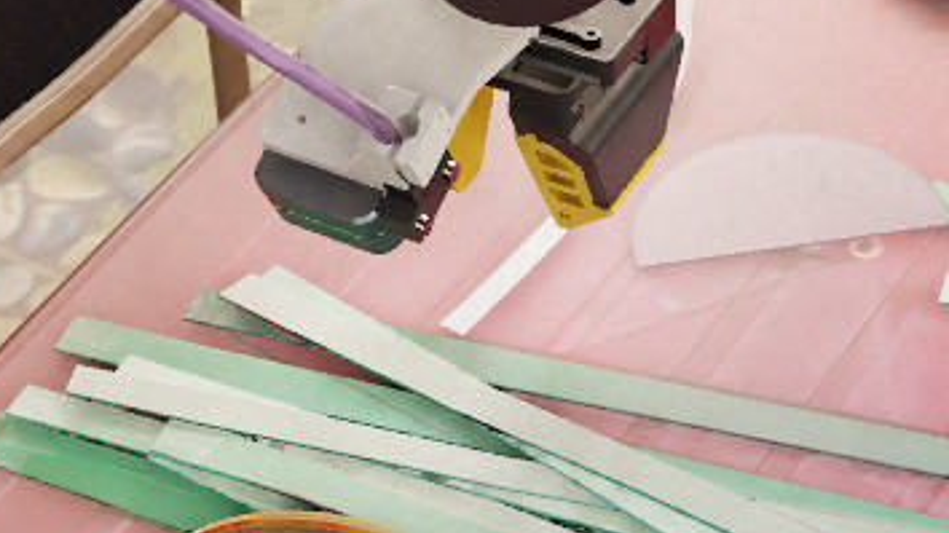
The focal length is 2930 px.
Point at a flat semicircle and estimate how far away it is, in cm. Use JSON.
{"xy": [843, 196], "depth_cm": 93.6}
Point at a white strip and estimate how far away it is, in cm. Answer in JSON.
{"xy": [499, 279], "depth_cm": 91.5}
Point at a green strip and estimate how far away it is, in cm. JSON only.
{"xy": [642, 507], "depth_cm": 83.3}
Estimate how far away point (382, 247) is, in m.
0.825
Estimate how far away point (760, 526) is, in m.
0.824
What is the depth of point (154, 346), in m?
0.911
